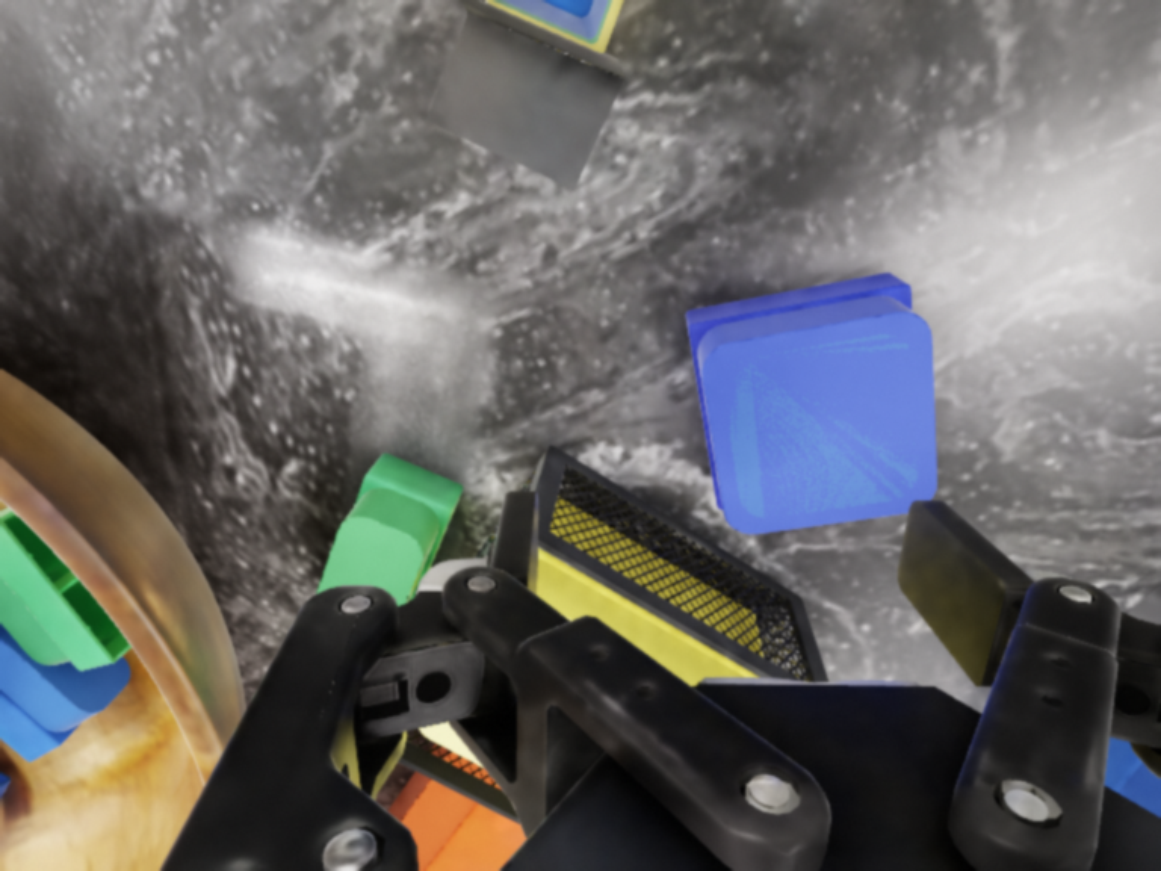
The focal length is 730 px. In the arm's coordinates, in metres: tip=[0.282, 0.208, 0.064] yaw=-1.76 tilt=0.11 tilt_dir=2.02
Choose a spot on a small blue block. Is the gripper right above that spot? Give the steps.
Small blue block: at (835, 418)
Where the gripper would land: (694, 399)
Gap right in the image: about 0.036 m
Gap up in the image: about 0.011 m (as if seen from straight overhead; perspective puts the point's pixel below the landing spot)
Image right, in the arm's axes = (cos(yaw), sin(yaw)) = (cos(-1.76), sin(-1.76)) = (-0.188, -0.982)
Image up, in the arm's axes = (-sin(yaw), cos(yaw)) = (0.982, -0.188)
Move = gap right * image right + gap up * image up = 0.036 * (-0.188, -0.982) + 0.011 * (0.982, -0.188) = (0.004, -0.037) m
New position = tip + move = (0.282, 0.208) + (0.004, -0.037) = (0.286, 0.171) m
Distance to move = sqrt(0.004^2 + (-0.037)^2) = 0.037 m
Lined up (within 0.02 m)? 0.037 >= 0.02, so no
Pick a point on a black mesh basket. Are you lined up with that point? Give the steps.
Black mesh basket: at (582, 563)
Where the gripper would land: (694, 399)
Gap right in the image: about -0.031 m
Gap up in the image: about -0.027 m
Image right, in the arm's axes = (cos(yaw), sin(yaw)) = (cos(-1.76), sin(-1.76)) = (-0.188, -0.982)
Image up, in the arm's axes = (-sin(yaw), cos(yaw)) = (0.982, -0.188)
Move = gap right * image right + gap up * image up = -0.031 * (-0.188, -0.982) + (-0.027) * (0.982, -0.188) = (-0.021, 0.036) m
New position = tip + move = (0.282, 0.208) + (-0.021, 0.036) = (0.261, 0.244) m
Distance to move = sqrt((-0.021)^2 + 0.036^2) = 0.042 m
Lined up (within 0.02 m)? 0.042 >= 0.02, so no
